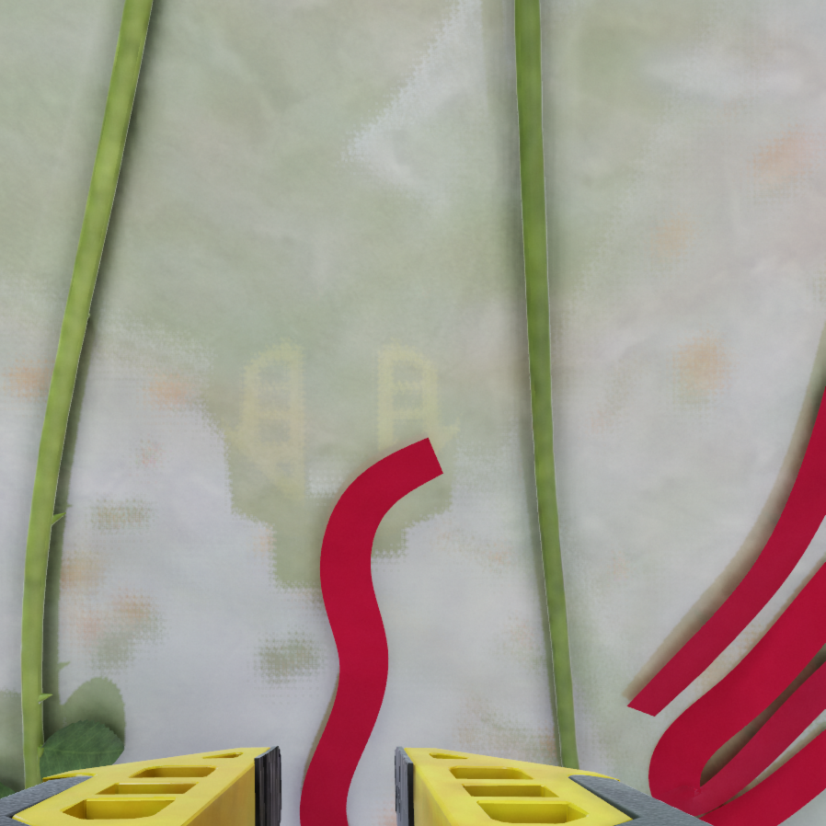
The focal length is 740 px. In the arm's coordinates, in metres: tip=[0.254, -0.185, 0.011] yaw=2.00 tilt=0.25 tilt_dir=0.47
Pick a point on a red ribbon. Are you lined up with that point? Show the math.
Red ribbon: pixel (349, 563)
Going straight down, the gripper lands at: (338, 624)
Error right in the picture ≈ 0.003 m
Error up in the picture ≈ 0.015 m
Picture right, in the arm's axes = (cos(yaw), sin(yaw)) = (cos(2.00), sin(2.00)) = (-0.416, 0.909)
Picture up, in the arm's axes = (-sin(yaw), cos(yaw)) = (-0.909, -0.416)
Move = error right * picture right + error up * picture up = 0.003 * (-0.416, 0.909) + 0.015 * (-0.909, -0.416) = (-0.015, -0.004) m
New position = tip + move = (0.254, -0.185) + (-0.015, -0.004) = (0.239, -0.189) m
Distance to move = sqrt((-0.015)^2 + (-0.004)^2) = 0.016 m
Lined up (within 0.02 m)? 0.016 < 0.02, so yes
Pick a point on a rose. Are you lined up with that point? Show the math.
Rose: pixel (76, 739)
Going straight down, the gripper lands at: (338, 624)
Error right in the picture ≈ -0.063 m
Error up in the picture ≈ -0.029 m
Picture right, in the arm's axes = (cos(yaw), sin(yaw)) = (cos(2.00), sin(2.00)) = (-0.416, 0.909)
Picture up, in the arm's axes = (-sin(yaw), cos(yaw)) = (-0.909, -0.416)
Move = error right * picture right + error up * picture up = -0.063 * (-0.416, 0.909) + (-0.029) * (-0.909, -0.416) = (0.053, -0.045) m
New position = tip + move = (0.254, -0.185) + (0.053, -0.045) = (0.307, -0.230) m
Distance to move = sqrt(0.053^2 + (-0.045)^2) = 0.070 m
Lined up (within 0.02 m)? 0.070 >= 0.02, so no
